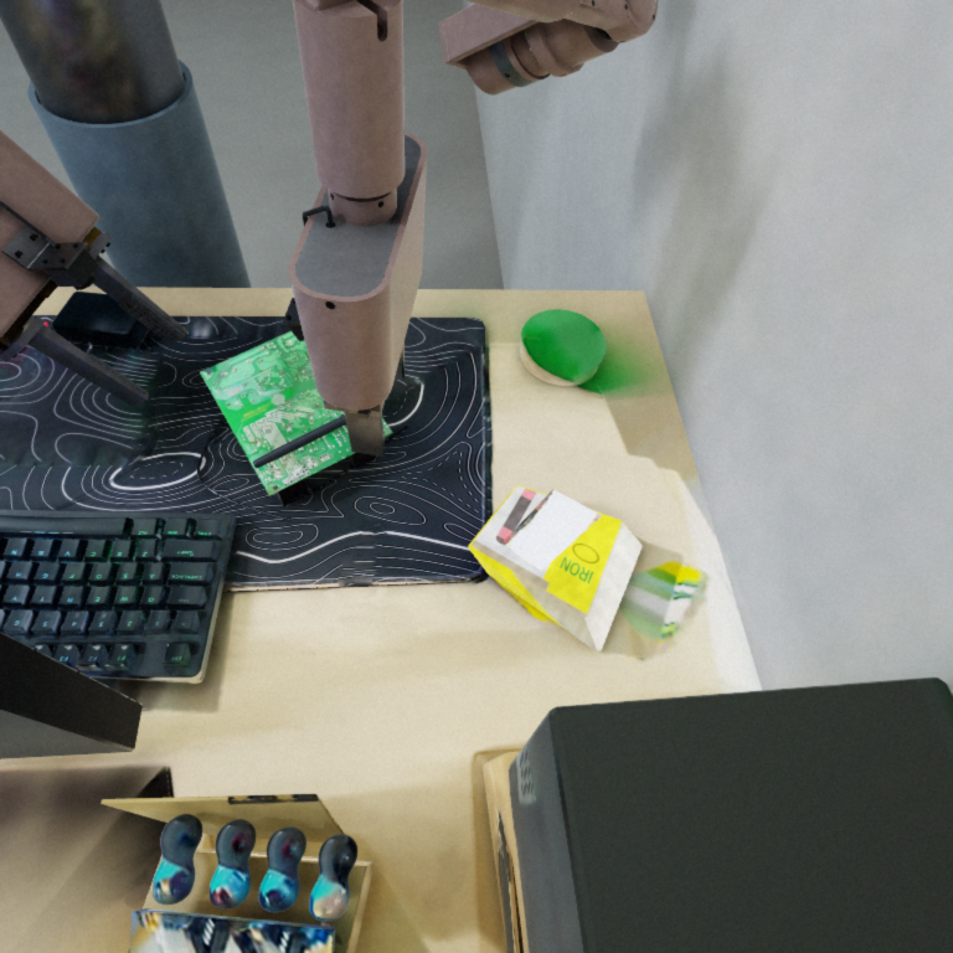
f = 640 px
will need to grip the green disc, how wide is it That'd be about 86mm.
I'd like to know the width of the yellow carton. Somewhere near 125mm.
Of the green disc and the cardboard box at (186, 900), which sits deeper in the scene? The more distant is the green disc.
